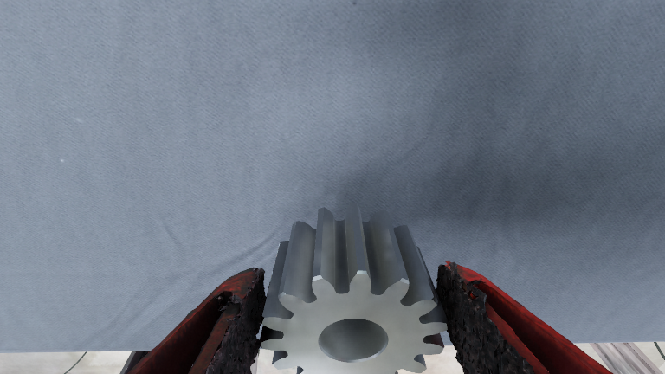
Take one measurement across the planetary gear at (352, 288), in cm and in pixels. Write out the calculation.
Actual size: about 3.7 cm
Opposite edges: (268, 288), (435, 288)
Apparent size = 435 - 268 = 167 px
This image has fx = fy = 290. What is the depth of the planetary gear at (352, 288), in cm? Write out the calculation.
Depth = focal length * actual size / apparent size = 290 * 3.7 / 167 = 6.4 cm
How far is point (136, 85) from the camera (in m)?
0.110
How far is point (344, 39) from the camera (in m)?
0.104
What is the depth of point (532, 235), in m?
0.147
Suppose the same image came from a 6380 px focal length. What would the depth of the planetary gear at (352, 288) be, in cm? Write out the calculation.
Depth = focal length * actual size / apparent size = 6380 * 3.7 / 167 = 141.4 cm
